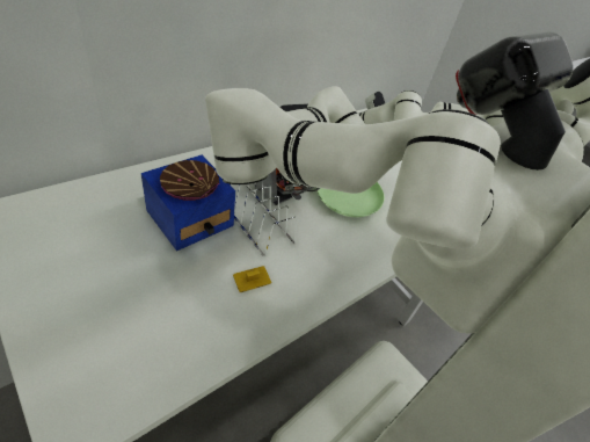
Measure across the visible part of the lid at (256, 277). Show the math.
Physical size ~ 6.7 cm
Edge pixels: (236, 283), (267, 274)
Size in the image = sqrt((267 - 236)**2 + (283 - 274)**2) = 32 px
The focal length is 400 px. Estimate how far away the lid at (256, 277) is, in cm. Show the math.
Depth = focal length * physical size / size in the image = 400 * 6.7 / 32 = 83.8 cm
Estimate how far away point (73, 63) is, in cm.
77.8
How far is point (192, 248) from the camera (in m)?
0.878
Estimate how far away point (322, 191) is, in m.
1.101
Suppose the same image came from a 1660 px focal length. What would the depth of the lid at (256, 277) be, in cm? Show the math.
Depth = focal length * physical size / size in the image = 1660 * 6.7 / 32 = 347.6 cm
